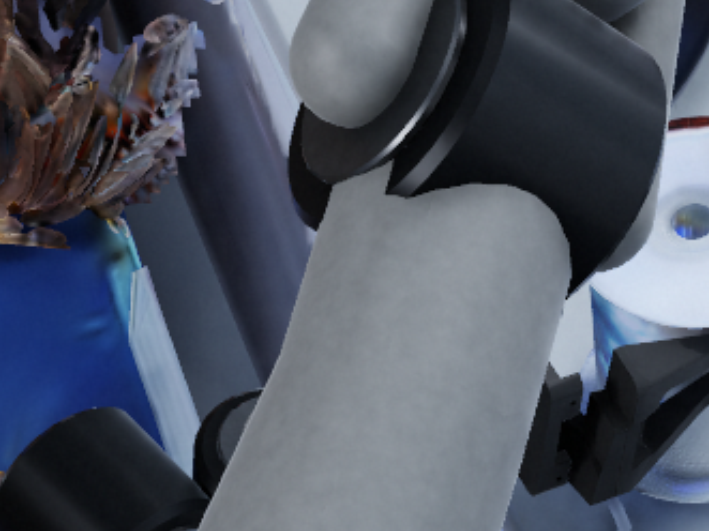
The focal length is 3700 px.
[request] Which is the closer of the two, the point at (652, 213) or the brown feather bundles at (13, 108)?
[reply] the point at (652, 213)
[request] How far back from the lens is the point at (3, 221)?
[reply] 176.9 centimetres
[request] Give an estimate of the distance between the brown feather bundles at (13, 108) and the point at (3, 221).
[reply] 6.4 centimetres
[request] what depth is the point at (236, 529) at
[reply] 91.3 centimetres
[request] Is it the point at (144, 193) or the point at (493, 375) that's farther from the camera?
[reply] the point at (144, 193)
